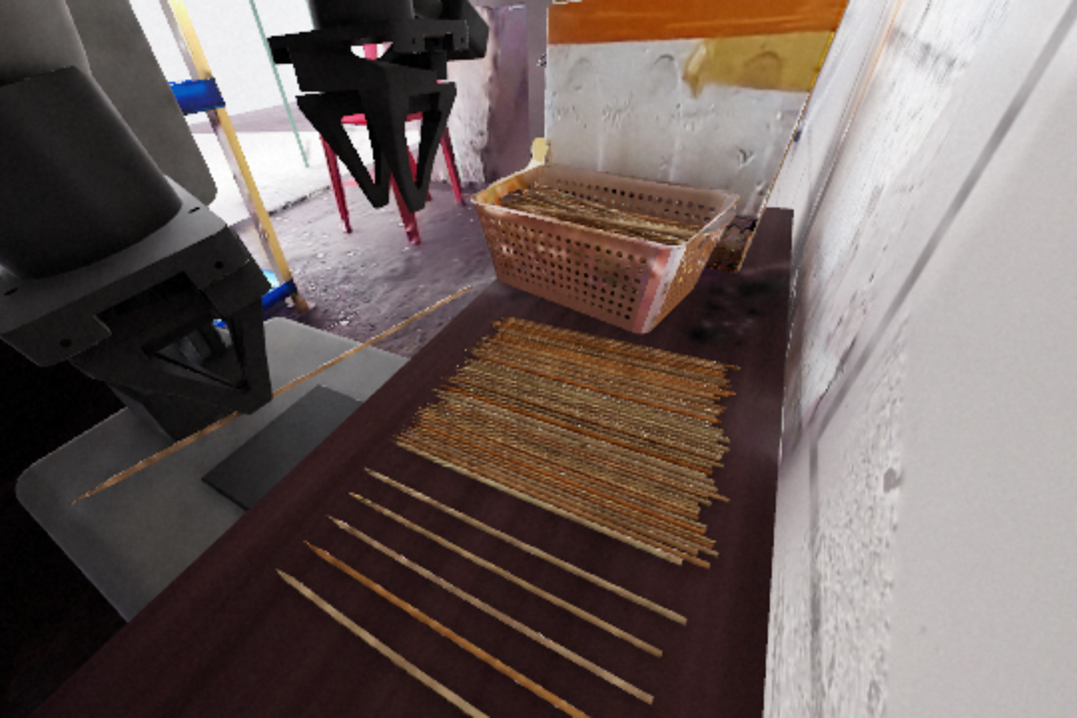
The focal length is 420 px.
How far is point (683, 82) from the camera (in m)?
0.424
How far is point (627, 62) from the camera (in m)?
0.441
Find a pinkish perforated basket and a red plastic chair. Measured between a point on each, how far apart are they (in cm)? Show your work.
Pinkish perforated basket: at (663, 274), depth ≈ 36.3 cm
Red plastic chair: at (326, 148), depth ≈ 152.9 cm
Gap in the image plane ≈ 102.2 cm
Depth gap = 152.9 - 36.3 = 116.6 cm
Total distance = √(gap in the image plane² + depth gap²) = √(102.2² + 116.6²) = 155.0 cm
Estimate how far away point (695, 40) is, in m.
0.401
